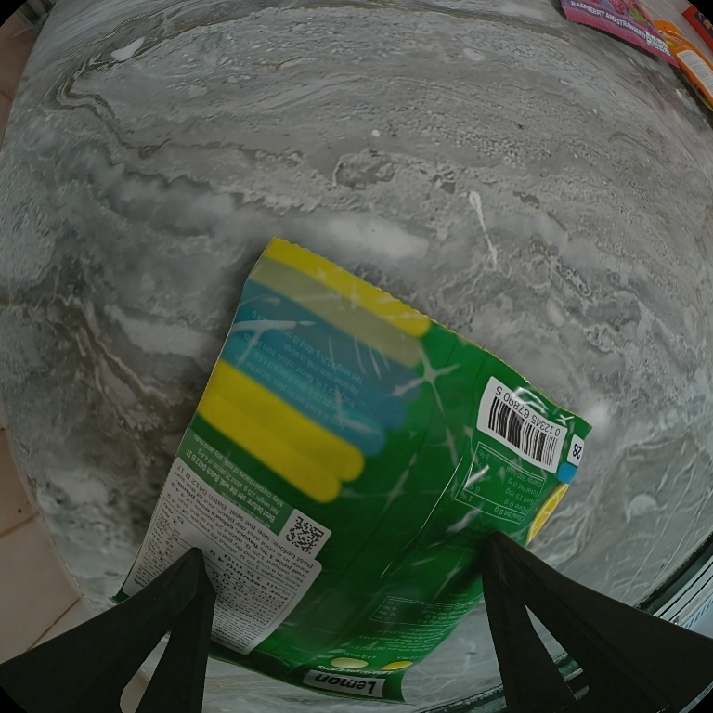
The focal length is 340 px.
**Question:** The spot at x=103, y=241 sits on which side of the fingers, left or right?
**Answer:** Left, I think.

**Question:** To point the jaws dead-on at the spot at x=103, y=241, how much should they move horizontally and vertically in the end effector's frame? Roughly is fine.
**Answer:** In the gripper frame, pointing the fingers straight at the spot at x=103, y=241 calls for a shift of 9 centimeters to the left and 10 centimeters up.

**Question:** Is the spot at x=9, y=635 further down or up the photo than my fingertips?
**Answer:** In the photo, the spot at x=9, y=635 appears further down.

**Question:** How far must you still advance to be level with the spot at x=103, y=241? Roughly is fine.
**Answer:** 5 centimeters ahead.

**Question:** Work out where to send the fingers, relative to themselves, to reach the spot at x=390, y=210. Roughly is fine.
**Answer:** The move is 2 centimeters to the right, 10 centimeters up and 5 centimeters forward.

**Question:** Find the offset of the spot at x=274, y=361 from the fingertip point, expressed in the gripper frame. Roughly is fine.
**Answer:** 2 centimeters to the left, 6 centimeters up and 2 centimeters forward, gripper frame.

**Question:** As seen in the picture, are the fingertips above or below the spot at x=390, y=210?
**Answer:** In the picture, the fingertips are below the spot at x=390, y=210.

